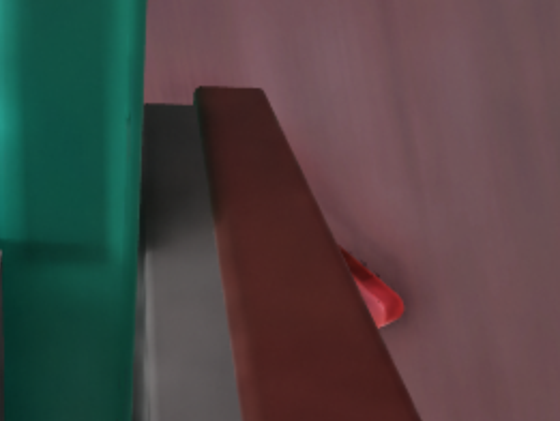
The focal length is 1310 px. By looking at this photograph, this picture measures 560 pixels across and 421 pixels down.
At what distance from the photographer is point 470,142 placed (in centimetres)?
23.6

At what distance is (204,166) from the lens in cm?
6.2

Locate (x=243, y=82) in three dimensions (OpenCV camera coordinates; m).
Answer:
(-0.008, -0.026, 0.271)

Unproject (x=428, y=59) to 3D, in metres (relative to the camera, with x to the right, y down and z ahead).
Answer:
(0.026, -0.027, 0.239)

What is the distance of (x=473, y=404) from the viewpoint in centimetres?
24.8

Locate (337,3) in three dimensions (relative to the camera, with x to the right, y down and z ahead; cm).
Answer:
(1.1, -3.9, 25.0)

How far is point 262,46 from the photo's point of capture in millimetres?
265

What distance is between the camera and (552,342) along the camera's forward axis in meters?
0.233

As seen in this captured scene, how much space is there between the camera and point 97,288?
53 millimetres

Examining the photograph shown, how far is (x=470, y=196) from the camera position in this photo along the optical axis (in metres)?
0.239

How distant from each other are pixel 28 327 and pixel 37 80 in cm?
1.1

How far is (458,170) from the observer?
23.9 cm

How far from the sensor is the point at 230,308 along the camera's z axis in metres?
0.049
